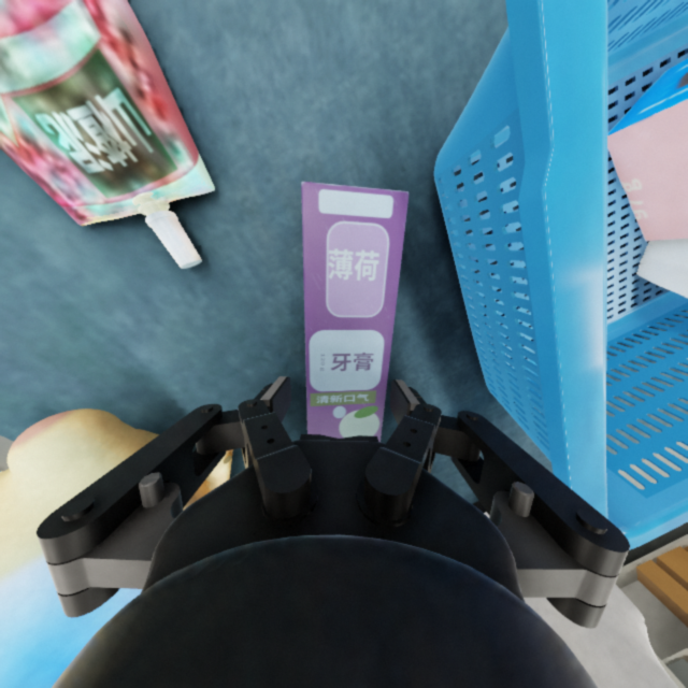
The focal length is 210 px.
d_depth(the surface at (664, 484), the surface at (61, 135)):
23 millimeters
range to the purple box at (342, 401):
144 millimeters
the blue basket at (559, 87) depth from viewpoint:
43 millimeters
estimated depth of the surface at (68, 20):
84 millimeters
